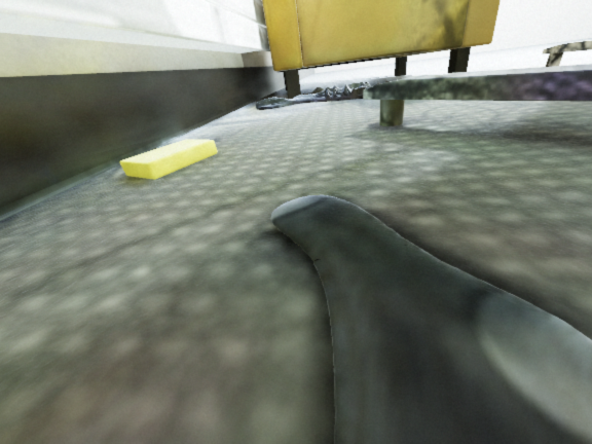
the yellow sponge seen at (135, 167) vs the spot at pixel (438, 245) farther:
yellow sponge seen at (135, 167)
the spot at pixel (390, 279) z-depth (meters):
0.118
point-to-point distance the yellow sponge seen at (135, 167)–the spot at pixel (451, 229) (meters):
0.375
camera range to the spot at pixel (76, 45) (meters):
0.397
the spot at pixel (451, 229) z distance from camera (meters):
0.164
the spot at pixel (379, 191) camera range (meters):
0.227
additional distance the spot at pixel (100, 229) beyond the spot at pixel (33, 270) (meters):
0.043
